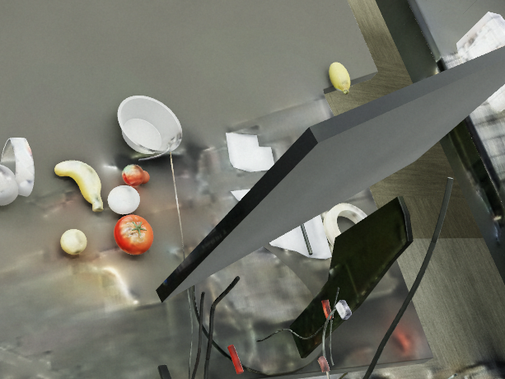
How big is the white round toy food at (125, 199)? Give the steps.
Actual size ≈ 4.8 cm
Opposite edges: (108, 199), (139, 199)
Size in pixels = 139 - 108 = 31 px
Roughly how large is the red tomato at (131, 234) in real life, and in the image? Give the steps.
Actual size ≈ 5.8 cm
Opposite edges: (113, 234), (153, 234)
Size in pixels = 153 - 113 = 40 px
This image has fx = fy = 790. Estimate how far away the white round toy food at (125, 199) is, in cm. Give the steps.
Depth = focal length * actual size / size in pixels = 790 * 4.8 / 31 = 122.3 cm
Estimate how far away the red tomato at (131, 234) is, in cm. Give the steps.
Depth = focal length * actual size / size in pixels = 790 * 5.8 / 40 = 114.5 cm
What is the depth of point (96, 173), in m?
1.245
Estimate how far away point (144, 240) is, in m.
1.176
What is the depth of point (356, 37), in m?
1.844
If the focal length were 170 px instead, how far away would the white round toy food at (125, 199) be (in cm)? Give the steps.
Depth = focal length * actual size / size in pixels = 170 * 4.8 / 31 = 26.3 cm
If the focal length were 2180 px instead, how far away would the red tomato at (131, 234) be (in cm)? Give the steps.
Depth = focal length * actual size / size in pixels = 2180 * 5.8 / 40 = 316.1 cm
